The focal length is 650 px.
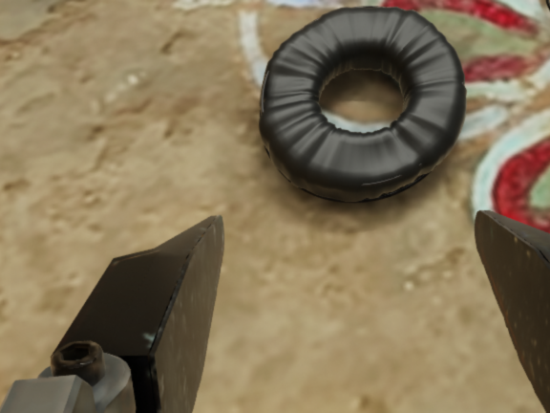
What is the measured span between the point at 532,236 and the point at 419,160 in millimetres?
141

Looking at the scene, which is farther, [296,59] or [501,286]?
[296,59]

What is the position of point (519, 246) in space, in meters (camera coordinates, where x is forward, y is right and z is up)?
(0.102, 0.039, -0.006)

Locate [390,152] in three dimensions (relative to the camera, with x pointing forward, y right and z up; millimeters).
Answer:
(246, 44, 21)

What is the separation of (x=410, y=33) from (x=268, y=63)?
58 mm

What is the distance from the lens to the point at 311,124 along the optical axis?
248mm

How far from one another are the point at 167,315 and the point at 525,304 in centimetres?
5.5

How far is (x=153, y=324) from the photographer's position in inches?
3.18

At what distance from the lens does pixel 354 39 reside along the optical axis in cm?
26.0

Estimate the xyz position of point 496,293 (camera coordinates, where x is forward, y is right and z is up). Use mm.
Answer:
(116, 40, -16)

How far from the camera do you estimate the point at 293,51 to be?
260 mm

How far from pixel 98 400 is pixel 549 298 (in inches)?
2.41

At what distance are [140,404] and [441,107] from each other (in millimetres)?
197

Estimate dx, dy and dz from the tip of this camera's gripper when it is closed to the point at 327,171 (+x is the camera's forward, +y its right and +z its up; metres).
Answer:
(0.109, 0.005, 0.017)

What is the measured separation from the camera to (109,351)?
2.98 inches

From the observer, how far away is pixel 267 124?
0.25 metres

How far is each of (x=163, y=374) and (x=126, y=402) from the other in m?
0.01

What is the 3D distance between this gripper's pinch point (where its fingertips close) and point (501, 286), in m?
0.03

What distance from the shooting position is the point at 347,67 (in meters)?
0.27

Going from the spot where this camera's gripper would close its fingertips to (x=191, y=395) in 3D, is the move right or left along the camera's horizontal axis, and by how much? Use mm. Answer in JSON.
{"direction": "left", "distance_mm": 27}

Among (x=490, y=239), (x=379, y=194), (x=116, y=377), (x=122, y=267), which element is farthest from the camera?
(x=379, y=194)

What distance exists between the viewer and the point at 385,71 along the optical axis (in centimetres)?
26.9

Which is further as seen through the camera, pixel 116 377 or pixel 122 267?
pixel 122 267

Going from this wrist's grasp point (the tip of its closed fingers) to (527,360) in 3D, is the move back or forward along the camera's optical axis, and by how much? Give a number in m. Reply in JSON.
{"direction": "back", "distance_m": 0.033}

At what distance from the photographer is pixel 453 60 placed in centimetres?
25.5

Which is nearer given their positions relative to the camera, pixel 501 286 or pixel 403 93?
pixel 501 286

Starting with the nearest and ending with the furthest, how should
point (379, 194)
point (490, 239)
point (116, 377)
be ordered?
point (116, 377) < point (490, 239) < point (379, 194)
